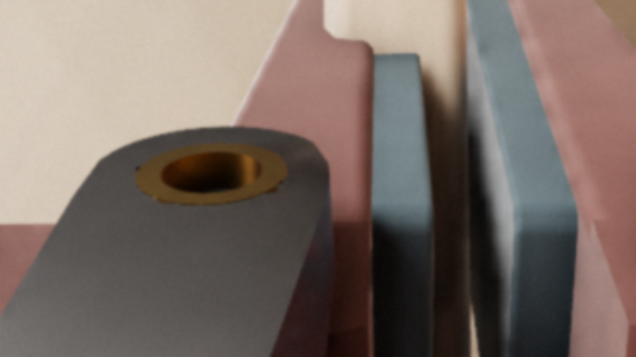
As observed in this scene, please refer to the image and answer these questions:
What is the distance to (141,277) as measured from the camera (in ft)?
0.129

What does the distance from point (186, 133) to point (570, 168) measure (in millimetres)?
20

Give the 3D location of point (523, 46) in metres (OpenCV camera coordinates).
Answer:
(0.014, -0.009, 0.079)

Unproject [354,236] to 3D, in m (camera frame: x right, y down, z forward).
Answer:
(0.002, 0.003, 0.052)

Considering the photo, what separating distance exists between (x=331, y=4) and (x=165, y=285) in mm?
44

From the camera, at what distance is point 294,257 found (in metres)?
0.040

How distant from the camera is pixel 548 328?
59mm

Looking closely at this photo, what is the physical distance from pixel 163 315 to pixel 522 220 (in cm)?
2.4

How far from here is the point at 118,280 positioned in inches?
1.54

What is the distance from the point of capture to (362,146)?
6.2 centimetres

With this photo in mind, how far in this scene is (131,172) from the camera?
1.86 inches

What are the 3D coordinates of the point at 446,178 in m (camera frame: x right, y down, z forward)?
(0.008, 0.000, 0.077)

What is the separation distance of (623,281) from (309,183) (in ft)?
0.044

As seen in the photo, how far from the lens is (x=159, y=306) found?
3.8 cm

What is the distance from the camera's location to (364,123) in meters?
0.065

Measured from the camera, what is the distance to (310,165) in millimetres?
48
